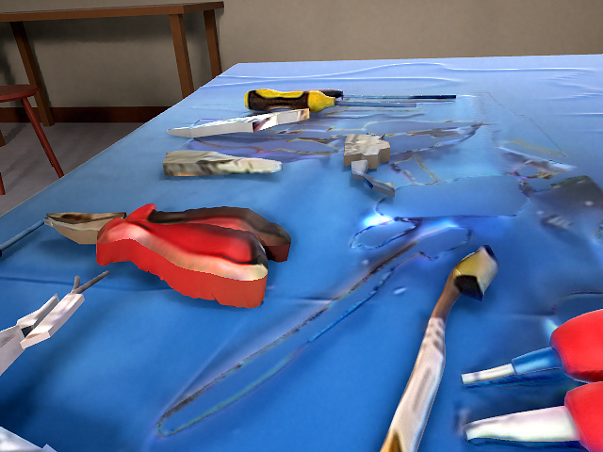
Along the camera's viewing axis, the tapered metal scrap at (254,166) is 36.3 cm out.
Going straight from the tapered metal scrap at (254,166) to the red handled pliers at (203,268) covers 15.7 cm.
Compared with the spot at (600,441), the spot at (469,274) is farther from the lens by 8.0 cm.
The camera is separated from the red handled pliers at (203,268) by 22.4 cm.
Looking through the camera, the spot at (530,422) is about 14.1 cm away.
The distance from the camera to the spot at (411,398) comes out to 15.0 cm.
